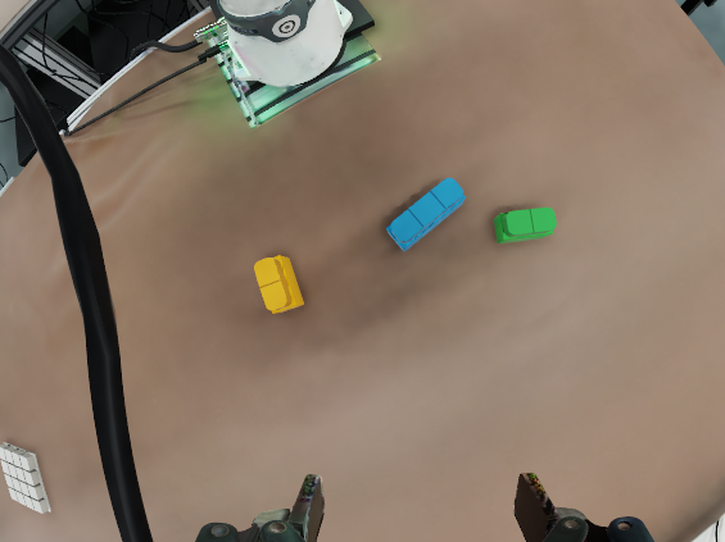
horizontal and vertical fingertip correction for the spot at 293,232: 14.6 cm left; 12.7 cm up
horizontal and vertical fingertip correction for the yellow block at pixel 282,283: 14.2 cm left; 6.7 cm up
horizontal and vertical fingertip correction for the blue block at pixel 422,224: 1.5 cm right; 13.2 cm up
horizontal and vertical fingertip correction for the green block at pixel 529,222: 13.4 cm right; 13.6 cm up
horizontal and vertical fingertip correction for the spot at 377,537: 4.2 cm left; 28.8 cm down
